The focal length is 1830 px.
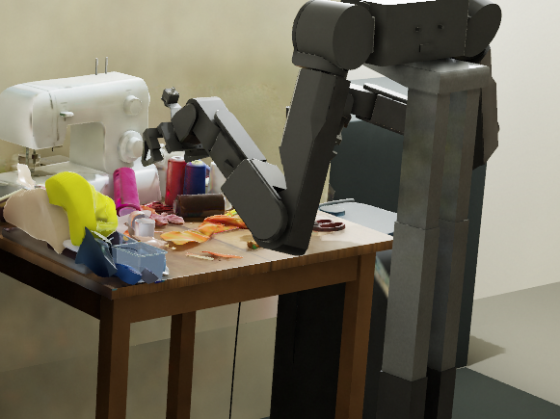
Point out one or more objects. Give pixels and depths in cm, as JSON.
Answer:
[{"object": "brown thread spool", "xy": [212, 200], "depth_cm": 407.1}, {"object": "orange patterned fabric", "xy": [213, 222], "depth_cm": 400.8}, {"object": "yellow fabric", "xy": [97, 214], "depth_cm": 363.8}, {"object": "beige crumpled sheet", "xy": [43, 222], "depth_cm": 368.3}]

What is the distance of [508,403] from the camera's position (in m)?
5.188

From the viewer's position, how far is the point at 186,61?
14.710ft

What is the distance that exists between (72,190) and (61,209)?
78 mm

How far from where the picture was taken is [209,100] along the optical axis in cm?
353.7

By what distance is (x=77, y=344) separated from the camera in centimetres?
447.1

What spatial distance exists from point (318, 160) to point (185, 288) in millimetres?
515

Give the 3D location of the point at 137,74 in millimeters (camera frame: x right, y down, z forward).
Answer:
(-342, -323, 4395)

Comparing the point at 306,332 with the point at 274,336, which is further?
the point at 274,336

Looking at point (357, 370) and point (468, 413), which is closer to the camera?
point (357, 370)

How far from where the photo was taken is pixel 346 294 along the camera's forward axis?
4063mm

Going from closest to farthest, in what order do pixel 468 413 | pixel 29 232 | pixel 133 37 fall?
1. pixel 29 232
2. pixel 133 37
3. pixel 468 413

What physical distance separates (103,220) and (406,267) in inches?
24.11

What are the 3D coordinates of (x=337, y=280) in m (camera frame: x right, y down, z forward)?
(0.126, 0.155, 3.994)

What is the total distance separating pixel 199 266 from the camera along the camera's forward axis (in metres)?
3.723

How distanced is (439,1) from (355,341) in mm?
902

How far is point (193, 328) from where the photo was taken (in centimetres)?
457.0

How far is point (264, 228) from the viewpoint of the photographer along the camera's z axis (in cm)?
333.1
